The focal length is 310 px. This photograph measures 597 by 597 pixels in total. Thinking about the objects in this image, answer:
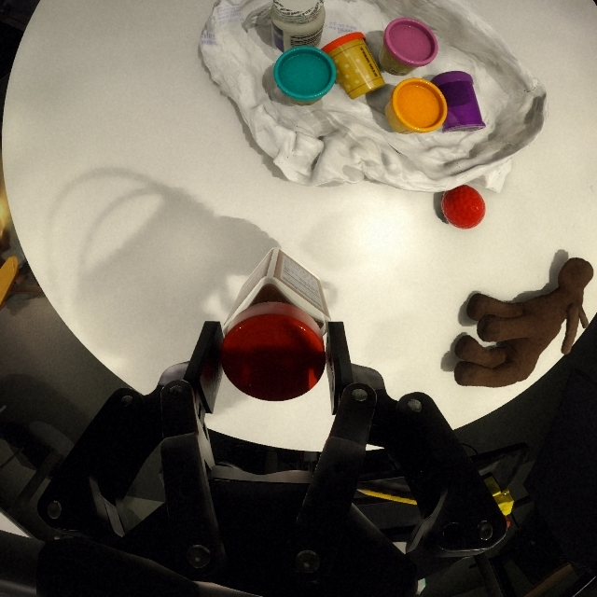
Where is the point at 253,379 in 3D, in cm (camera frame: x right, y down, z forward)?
(-1.9, 3.4, 12.6)

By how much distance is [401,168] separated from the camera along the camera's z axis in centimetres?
24.1

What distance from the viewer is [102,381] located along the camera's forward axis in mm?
1222

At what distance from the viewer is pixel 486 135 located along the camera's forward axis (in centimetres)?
25.6

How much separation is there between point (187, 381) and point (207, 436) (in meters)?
0.025

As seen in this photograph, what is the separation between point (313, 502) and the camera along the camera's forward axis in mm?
65

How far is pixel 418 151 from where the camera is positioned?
26.2cm

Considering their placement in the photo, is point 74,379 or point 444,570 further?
point 74,379

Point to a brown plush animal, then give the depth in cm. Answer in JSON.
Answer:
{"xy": [524, 328], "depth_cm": 28.1}

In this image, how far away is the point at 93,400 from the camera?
4.144 ft

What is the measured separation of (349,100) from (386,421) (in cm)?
26.8

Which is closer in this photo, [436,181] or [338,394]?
[338,394]

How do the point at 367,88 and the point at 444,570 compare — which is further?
the point at 444,570

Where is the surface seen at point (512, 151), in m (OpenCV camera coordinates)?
(0.199, -0.136, 0.216)

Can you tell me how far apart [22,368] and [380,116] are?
78.61 inches

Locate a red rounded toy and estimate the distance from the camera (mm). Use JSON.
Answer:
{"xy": [460, 207], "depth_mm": 257}

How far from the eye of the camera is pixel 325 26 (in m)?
0.224

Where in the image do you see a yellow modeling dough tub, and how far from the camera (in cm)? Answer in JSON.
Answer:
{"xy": [350, 68], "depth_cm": 21.3}

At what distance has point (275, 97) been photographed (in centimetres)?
24.6
